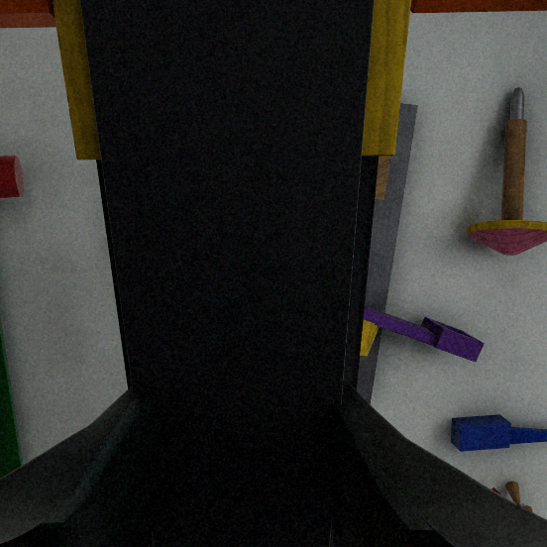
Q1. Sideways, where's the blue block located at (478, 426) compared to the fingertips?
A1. 121 mm right

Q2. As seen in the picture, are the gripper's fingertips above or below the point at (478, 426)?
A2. above

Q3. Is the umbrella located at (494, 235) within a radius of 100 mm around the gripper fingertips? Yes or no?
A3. no

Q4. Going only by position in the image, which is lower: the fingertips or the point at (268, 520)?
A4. the point at (268, 520)

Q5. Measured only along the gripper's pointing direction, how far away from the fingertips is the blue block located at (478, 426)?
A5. 91 mm

